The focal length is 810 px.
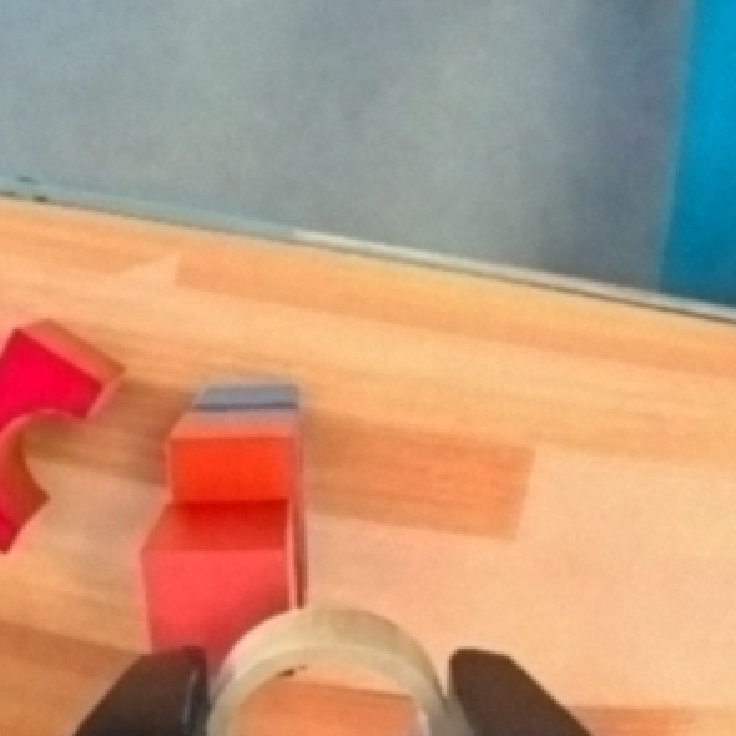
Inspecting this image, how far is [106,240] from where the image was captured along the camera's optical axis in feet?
0.748

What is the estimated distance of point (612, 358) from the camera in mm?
245

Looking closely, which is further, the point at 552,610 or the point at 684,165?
the point at 684,165

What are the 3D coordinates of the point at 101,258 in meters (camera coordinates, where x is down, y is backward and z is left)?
(-0.032, -0.229, 0.079)

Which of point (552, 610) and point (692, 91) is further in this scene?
point (692, 91)

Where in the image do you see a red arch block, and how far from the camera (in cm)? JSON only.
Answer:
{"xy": [3, 507], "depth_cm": 20.9}

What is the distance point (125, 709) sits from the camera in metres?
0.111

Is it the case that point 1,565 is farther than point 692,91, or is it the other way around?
point 692,91

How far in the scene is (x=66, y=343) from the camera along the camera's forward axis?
217 millimetres

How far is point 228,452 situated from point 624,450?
0.132 metres

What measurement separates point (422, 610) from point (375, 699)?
0.037 metres

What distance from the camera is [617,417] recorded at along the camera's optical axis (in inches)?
9.76

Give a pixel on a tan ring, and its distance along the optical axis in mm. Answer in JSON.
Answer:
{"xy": [353, 639], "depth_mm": 125}

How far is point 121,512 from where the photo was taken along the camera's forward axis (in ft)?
0.791

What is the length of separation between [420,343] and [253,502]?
0.266ft

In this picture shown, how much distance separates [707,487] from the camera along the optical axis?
254 millimetres

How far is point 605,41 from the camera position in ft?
2.473

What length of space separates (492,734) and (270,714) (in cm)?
16.7

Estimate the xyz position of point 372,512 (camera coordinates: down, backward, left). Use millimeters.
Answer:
(44, -247, -2)
